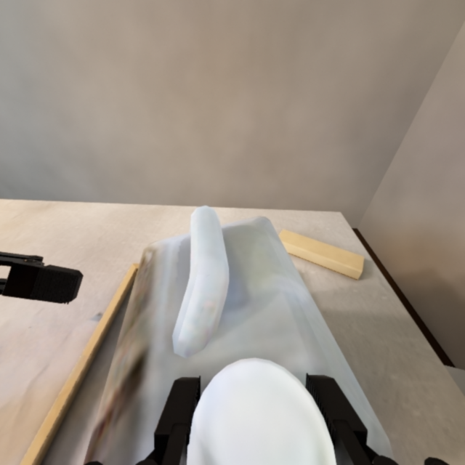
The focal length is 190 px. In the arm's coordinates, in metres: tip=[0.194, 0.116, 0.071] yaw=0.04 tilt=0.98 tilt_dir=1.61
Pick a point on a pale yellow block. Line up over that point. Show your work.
Pale yellow block: pixel (320, 256)
Spot straight below the gripper: (250, 402)
Gap right in the image ≈ 0.176 m
Gap up in the image ≈ 0.259 m
Image right, in the arm's axes = (cos(yaw), sin(yaw)) = (cos(0.04), sin(0.04)) = (0.999, 0.040)
Image up, in the arm's axes = (-sin(yaw), cos(yaw)) = (-0.040, 0.999)
Move = gap right * image right + gap up * image up = 0.176 * (0.999, 0.040) + 0.259 * (-0.040, 0.999) = (0.165, 0.266) m
New position = tip + move = (0.194, 0.116) + (0.165, 0.266) = (0.359, 0.382) m
Distance to move = sqrt(0.165^2 + 0.266^2) = 0.313 m
Lined up to begin with (within 0.02 m)? 0.313 >= 0.02, so no
